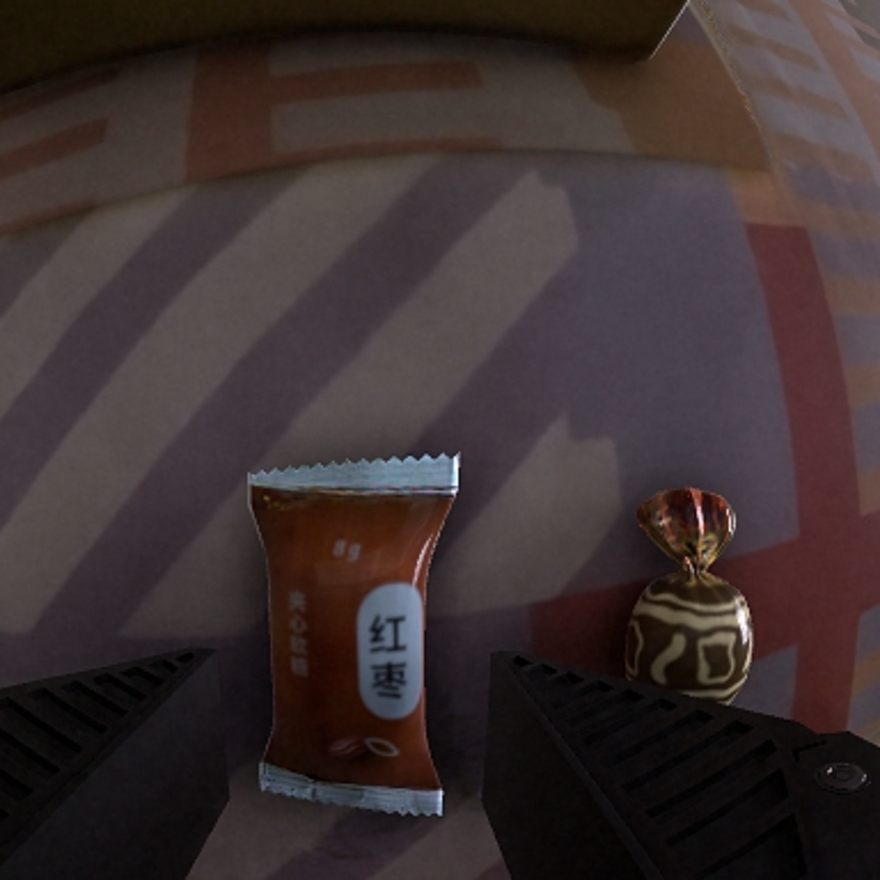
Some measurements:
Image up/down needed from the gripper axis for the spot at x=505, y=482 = up
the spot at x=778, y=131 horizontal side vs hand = right
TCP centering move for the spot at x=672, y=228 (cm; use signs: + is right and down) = (6.8, -9.3)
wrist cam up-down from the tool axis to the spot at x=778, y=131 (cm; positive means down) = -13.5
